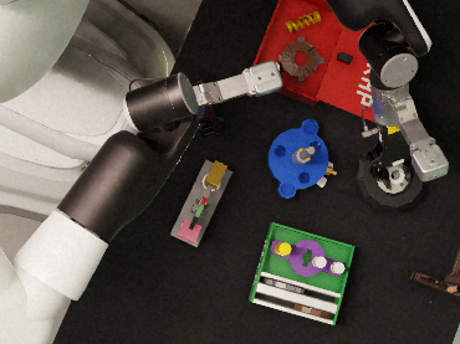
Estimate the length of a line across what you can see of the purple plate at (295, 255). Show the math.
Physical size ~ 5.9 cm
Opposite edges: (305, 239), (305, 276)
Size in the image = 276 - 239 = 37 px
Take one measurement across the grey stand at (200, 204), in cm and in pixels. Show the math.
Physical size ~ 13.7 cm
Opposite edges: (183, 240), (220, 162)
Size in the image = sqrt((220 - 183)**2 + (240 - 162)**2) = 86 px
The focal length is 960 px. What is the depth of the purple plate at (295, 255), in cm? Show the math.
Distance from the camera = focal length * physical size / size in the image = 960 * 5.9 / 37 = 153.1 cm
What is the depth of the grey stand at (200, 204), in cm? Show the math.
Distance from the camera = focal length * physical size / size in the image = 960 * 13.7 / 86 = 152.9 cm
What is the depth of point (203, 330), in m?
1.528
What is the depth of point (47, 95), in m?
1.975
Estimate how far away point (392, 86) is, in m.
1.362
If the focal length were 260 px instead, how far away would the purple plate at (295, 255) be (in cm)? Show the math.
Distance from the camera = focal length * physical size / size in the image = 260 * 5.9 / 37 = 41.5 cm
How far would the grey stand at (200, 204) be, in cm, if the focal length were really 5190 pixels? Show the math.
Distance from the camera = focal length * physical size / size in the image = 5190 * 13.7 / 86 = 826.8 cm
